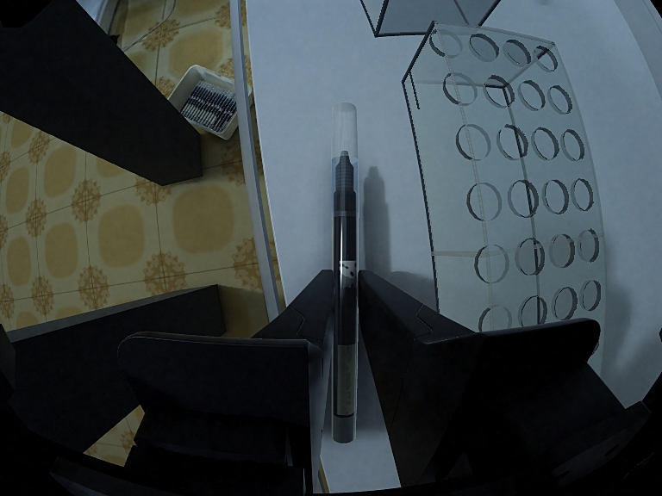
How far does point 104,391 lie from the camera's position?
293 millimetres

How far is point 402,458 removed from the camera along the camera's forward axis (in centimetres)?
6.5

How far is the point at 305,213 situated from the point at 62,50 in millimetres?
443

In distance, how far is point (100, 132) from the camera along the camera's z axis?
1.426 feet

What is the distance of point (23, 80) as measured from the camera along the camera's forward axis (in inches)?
8.70

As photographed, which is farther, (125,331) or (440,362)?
(125,331)

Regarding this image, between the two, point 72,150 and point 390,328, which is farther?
point 72,150

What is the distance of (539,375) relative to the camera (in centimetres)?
4.0

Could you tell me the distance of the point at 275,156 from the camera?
12.9 cm

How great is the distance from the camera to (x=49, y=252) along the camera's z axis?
82.3cm

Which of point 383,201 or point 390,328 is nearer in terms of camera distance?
point 390,328

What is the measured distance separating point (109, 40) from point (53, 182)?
0.821 metres

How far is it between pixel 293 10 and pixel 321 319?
0.153 metres

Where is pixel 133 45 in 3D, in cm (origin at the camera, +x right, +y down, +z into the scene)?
(-76.0, -78.0, 85.2)

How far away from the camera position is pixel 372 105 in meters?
0.131

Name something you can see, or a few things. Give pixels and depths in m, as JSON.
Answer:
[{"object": "pen", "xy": [343, 375], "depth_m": 0.105}]

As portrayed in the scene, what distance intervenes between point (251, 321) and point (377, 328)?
2.713ft

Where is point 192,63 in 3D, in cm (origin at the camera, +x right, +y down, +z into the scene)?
(-47.1, -63.0, 86.4)
